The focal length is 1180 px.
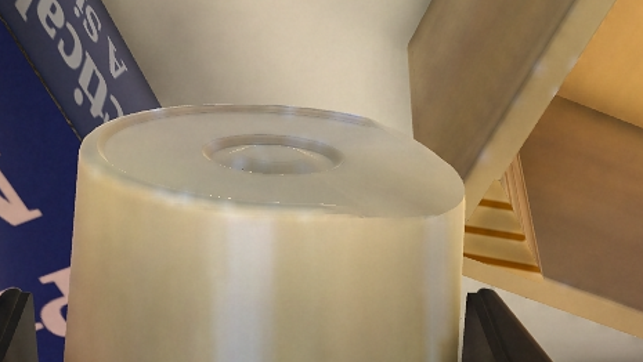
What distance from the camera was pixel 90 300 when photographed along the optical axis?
0.105m

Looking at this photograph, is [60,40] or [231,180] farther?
[60,40]

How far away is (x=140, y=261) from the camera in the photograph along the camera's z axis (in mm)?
100

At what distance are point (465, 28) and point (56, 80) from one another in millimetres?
66

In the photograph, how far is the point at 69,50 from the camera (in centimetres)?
19.4

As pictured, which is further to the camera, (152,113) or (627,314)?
(627,314)

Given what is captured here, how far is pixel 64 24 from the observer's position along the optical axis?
195 millimetres

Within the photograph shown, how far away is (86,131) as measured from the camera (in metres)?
0.190

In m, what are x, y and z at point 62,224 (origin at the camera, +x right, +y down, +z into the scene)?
(-0.043, 0.007, 0.196)

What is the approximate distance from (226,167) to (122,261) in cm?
1.3

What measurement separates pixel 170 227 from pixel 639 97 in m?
0.147

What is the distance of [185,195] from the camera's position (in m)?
0.097

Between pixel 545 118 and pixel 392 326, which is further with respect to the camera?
pixel 545 118

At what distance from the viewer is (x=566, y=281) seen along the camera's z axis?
6.93 inches

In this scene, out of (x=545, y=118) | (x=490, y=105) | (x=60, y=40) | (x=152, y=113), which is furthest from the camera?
(x=545, y=118)

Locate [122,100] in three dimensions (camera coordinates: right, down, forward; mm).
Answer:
(-36, -14, 209)

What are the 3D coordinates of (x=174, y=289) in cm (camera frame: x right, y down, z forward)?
(-1.2, 0.9, 9.9)

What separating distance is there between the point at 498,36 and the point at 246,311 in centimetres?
8.7

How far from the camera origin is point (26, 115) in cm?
18.4

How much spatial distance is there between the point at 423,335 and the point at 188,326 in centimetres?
2.1

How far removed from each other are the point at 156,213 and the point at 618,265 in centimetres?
10.7

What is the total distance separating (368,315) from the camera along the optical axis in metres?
0.100

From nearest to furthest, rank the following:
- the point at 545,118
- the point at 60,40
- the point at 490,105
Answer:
the point at 490,105, the point at 60,40, the point at 545,118
